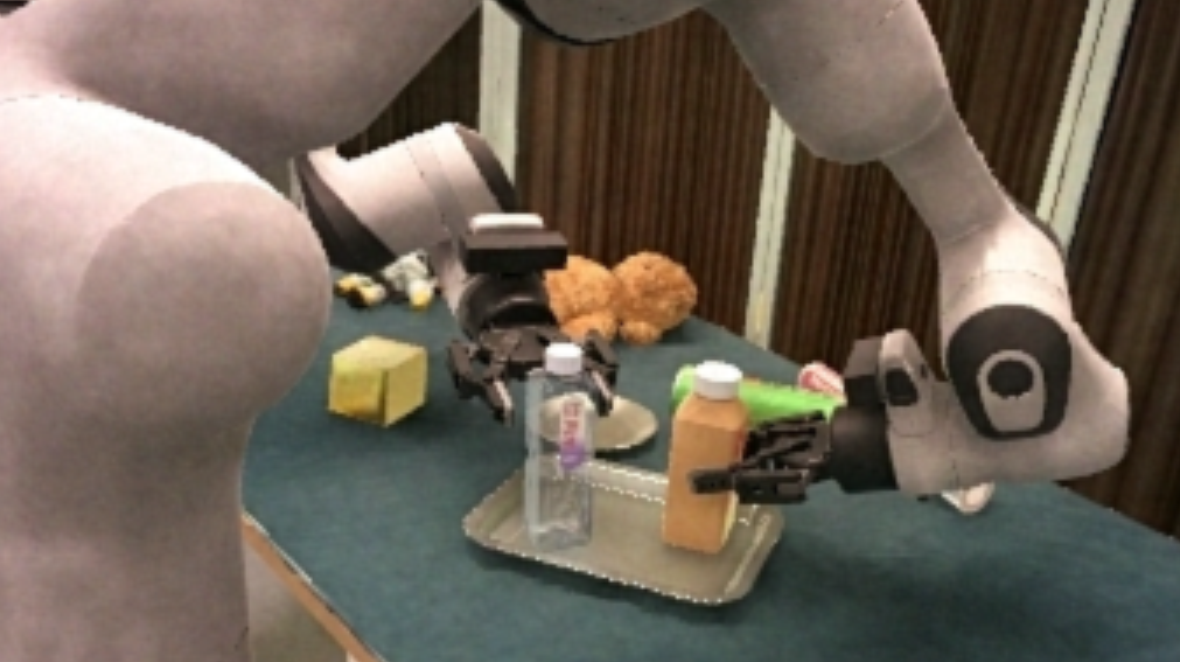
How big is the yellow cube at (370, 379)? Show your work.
True size ≈ 8.8 cm
Edges: (333, 373), (422, 388)
Size in the image = √((422 − 333)² + (388 − 373)²) = 90 px
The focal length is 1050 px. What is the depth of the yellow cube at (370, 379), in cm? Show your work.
Distance = focal length × true size / size in the image = 1050 × 8.8 / 90 = 102.7 cm
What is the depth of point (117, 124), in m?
0.370
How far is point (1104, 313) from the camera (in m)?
1.098
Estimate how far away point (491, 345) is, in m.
0.902
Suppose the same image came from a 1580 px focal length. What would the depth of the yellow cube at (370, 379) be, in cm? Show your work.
Distance = focal length × true size / size in the image = 1580 × 8.8 / 90 = 154.5 cm
